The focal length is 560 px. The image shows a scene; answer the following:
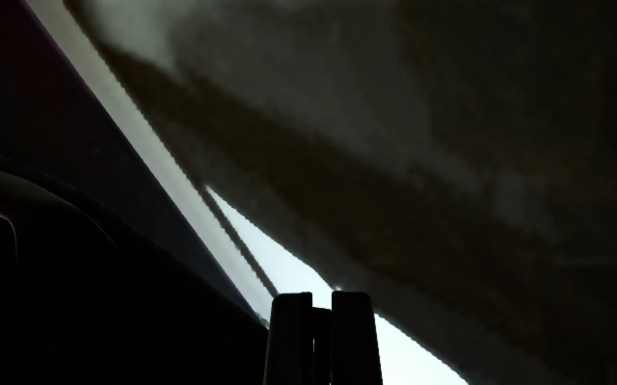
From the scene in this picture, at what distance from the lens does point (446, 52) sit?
0.392 ft

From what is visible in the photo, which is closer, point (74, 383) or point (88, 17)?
point (74, 383)

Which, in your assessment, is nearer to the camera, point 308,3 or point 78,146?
point 308,3

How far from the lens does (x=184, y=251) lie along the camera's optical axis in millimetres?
404

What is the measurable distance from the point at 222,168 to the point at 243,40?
147 millimetres

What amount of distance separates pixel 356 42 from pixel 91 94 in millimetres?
232

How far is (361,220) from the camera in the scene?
22.4 cm

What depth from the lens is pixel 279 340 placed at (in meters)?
0.078

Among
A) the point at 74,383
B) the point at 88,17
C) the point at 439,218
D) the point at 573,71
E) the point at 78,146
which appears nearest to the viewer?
the point at 573,71

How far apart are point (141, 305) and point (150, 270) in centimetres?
2.1

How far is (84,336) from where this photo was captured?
14.7 centimetres

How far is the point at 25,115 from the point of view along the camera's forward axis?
0.308m

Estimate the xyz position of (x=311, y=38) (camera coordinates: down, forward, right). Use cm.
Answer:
(-4.3, 15.5, 0.1)

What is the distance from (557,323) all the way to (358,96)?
90 millimetres

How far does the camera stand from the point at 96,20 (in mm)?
303

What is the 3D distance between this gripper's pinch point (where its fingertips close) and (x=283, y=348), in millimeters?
19

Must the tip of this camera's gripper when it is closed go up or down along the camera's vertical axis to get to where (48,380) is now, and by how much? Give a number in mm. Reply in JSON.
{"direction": "down", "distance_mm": 22}

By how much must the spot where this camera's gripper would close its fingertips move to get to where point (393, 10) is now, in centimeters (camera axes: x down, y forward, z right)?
(-6.5, 2.8, 1.7)

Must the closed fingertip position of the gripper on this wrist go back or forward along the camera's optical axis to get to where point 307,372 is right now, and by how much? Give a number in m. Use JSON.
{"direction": "back", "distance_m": 0.022}

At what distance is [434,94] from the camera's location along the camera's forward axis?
0.436 ft

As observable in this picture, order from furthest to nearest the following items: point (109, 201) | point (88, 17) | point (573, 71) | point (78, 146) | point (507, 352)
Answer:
1. point (109, 201)
2. point (78, 146)
3. point (88, 17)
4. point (507, 352)
5. point (573, 71)

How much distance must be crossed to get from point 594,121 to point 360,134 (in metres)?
0.079

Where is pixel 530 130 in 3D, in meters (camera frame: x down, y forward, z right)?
(-0.013, 0.117, 0.047)

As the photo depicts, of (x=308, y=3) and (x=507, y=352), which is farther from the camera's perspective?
(x=507, y=352)

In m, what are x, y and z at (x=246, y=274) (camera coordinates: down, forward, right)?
(0.080, 0.544, -0.061)

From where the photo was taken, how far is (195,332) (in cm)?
16.1

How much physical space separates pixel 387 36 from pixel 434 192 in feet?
0.177
